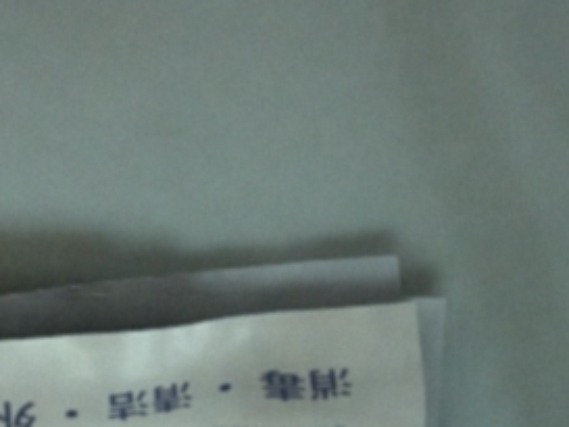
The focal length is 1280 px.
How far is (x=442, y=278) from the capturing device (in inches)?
4.79

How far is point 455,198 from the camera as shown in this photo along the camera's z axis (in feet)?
0.39

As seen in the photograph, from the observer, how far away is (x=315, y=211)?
4.66 inches

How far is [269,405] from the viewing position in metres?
0.12

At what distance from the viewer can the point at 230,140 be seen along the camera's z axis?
0.12 meters

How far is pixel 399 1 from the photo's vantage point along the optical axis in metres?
0.11

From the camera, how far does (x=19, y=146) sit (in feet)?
0.38

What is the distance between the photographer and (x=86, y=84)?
0.369 ft

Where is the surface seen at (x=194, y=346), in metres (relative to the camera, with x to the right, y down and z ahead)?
(-0.008, 0.012, 0.117)

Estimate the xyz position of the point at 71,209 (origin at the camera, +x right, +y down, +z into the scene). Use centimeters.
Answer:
(-1.9, 0.0, 11.7)

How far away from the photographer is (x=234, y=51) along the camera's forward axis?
0.369 feet
